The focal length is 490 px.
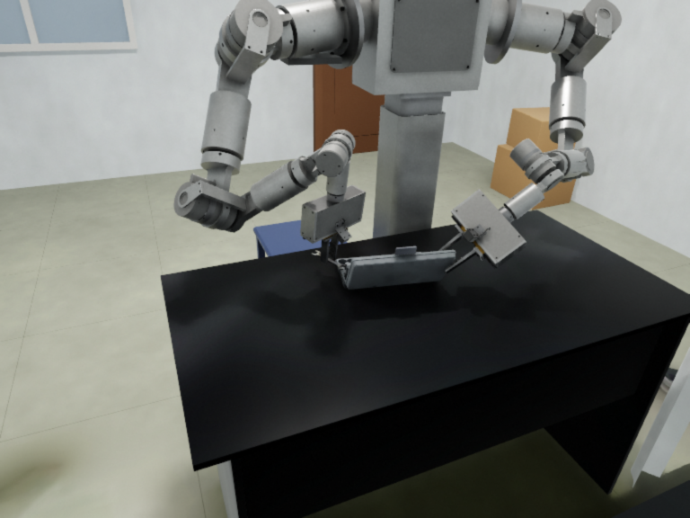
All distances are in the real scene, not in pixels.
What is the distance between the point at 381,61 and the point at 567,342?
2.666ft

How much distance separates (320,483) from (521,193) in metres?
0.760

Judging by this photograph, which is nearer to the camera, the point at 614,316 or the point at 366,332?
the point at 366,332

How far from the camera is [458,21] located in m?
1.275

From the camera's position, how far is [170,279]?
4.014 feet

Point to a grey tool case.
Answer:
(415,272)

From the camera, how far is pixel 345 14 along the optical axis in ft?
3.861

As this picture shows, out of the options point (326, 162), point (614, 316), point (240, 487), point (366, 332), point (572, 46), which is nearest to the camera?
point (240, 487)

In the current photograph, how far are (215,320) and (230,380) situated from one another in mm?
198

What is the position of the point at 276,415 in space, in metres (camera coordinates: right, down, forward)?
(-0.119, 0.271, 0.851)

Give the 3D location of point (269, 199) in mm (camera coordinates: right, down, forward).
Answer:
(-164, -131, 1071)

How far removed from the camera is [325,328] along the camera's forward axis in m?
1.064

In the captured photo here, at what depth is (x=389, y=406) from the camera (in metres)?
0.878

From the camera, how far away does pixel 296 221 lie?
2.138m

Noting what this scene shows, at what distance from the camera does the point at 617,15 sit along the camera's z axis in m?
1.349

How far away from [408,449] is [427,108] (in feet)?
2.966

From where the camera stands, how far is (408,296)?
1.181 meters

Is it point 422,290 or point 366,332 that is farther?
point 422,290
